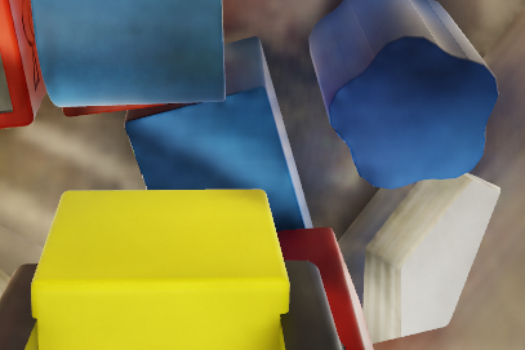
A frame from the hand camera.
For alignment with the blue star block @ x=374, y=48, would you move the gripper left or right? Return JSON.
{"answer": "right"}
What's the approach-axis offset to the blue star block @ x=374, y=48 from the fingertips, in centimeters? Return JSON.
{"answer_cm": 4.4}
